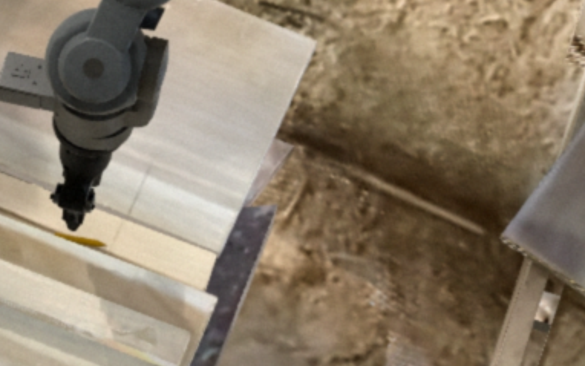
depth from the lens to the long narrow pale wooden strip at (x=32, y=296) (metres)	3.62
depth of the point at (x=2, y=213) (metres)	3.70
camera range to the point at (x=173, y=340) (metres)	3.62
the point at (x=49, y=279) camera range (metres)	3.63
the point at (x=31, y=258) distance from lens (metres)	3.66
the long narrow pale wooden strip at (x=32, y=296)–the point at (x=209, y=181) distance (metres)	0.22
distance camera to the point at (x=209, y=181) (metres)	3.72
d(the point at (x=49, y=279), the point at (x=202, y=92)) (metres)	0.26
